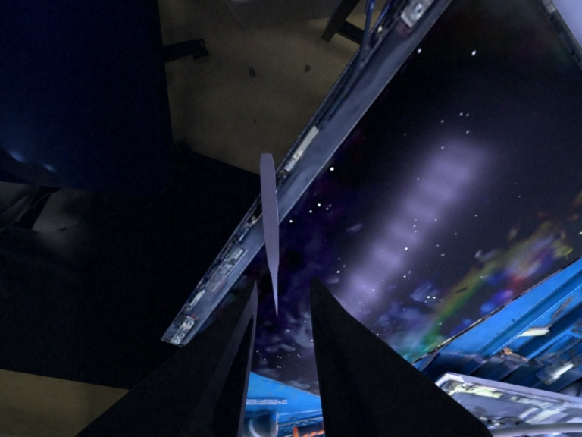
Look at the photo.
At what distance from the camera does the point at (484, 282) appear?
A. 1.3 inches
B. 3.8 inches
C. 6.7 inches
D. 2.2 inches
C.
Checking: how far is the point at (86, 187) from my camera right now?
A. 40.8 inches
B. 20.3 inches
B.
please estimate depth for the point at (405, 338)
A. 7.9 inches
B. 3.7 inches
A.
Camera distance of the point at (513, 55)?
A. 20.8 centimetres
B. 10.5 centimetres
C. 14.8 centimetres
B.
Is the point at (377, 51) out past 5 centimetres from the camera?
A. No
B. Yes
B.
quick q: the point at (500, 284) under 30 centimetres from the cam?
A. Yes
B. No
A.
